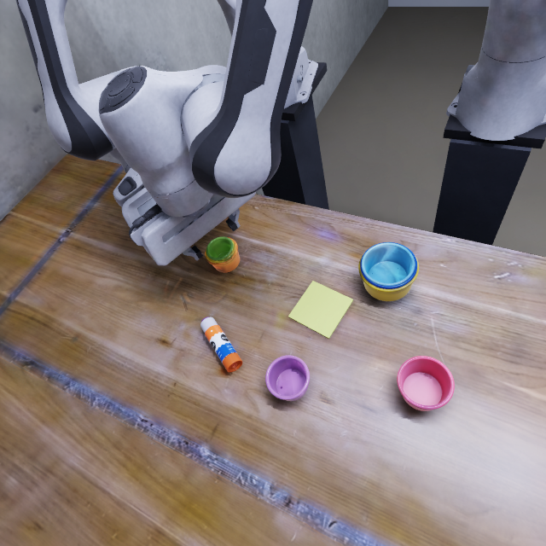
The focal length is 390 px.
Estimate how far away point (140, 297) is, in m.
0.73
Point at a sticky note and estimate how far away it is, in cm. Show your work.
Pixel: (320, 315)
Edges: (301, 297), (341, 319)
Size in pixels = √((341 − 301)² + (319 − 297)²) = 46 px
Physical size ≈ 7.7 cm
Depth = focal length × physical size ÷ size in pixels = 390 × 7.7 ÷ 46 = 65.3 cm
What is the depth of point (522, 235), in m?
1.58
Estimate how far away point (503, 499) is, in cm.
44.8
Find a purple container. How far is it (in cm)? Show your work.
Pixel: (282, 374)
Edges: (282, 399), (292, 355)
Size in pixels = √((292 − 282)² + (399 − 355)²) = 45 px
Physical size ≈ 6.2 cm
Depth = focal length × physical size ÷ size in pixels = 390 × 6.2 ÷ 45 = 53.7 cm
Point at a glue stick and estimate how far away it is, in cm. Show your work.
Pixel: (207, 325)
Edges: (203, 318), (237, 369)
Size in pixels = √((237 − 203)² + (369 − 318)²) = 61 px
Physical size ≈ 10.1 cm
Depth = focal length × physical size ÷ size in pixels = 390 × 10.1 ÷ 61 = 64.6 cm
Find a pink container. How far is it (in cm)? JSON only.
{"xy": [414, 376], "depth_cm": 53.8}
